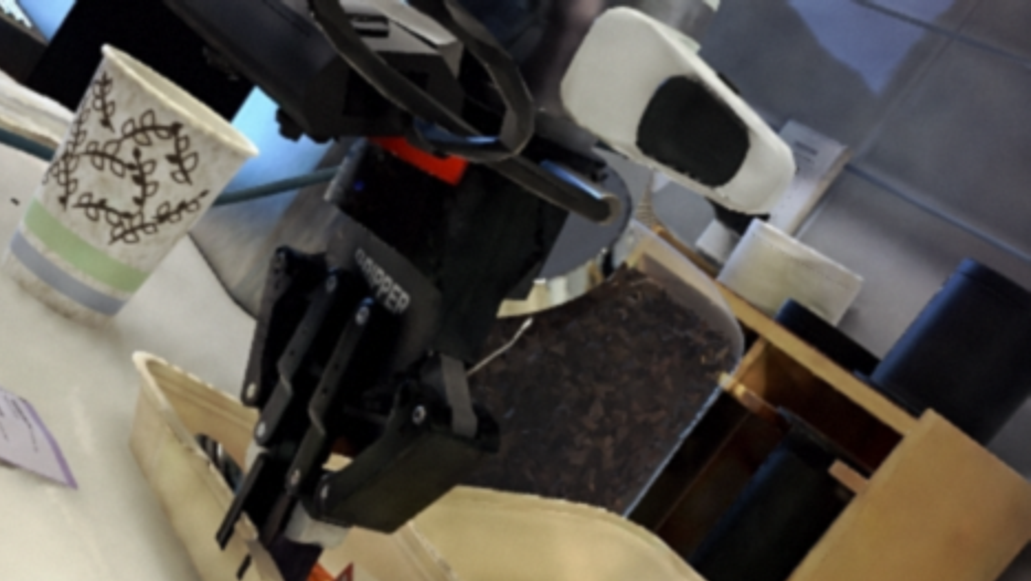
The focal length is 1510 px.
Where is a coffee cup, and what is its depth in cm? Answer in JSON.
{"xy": [82, 263], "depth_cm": 70.2}
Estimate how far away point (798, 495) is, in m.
0.778
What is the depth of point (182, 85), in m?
1.283
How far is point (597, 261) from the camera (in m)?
0.697
